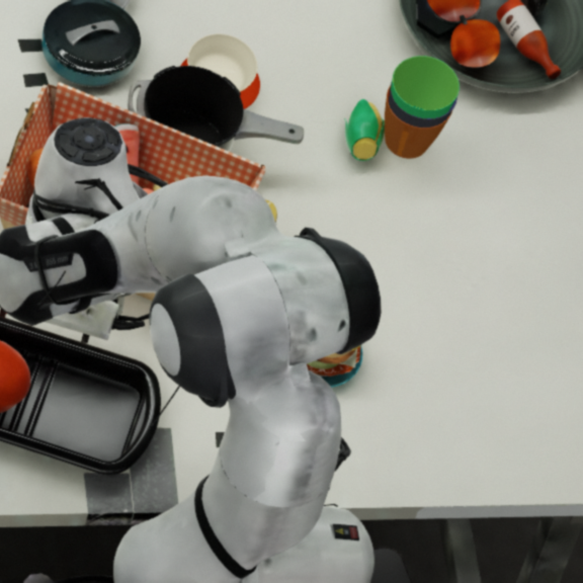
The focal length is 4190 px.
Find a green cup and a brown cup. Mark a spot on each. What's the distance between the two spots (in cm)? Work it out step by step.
Green cup: at (419, 93), depth ≈ 482.3 cm
Brown cup: at (407, 145), depth ≈ 480.5 cm
Offset across the image ≈ 6.2 cm
Depth offset = 482.3 - 480.5 = 1.8 cm
Straight-line distance = √(offset across the image² + depth offset²) = √(6.2² + 1.8²) = 6.5 cm
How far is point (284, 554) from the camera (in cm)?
403.1
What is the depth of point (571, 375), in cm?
470.2
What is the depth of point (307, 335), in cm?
382.6
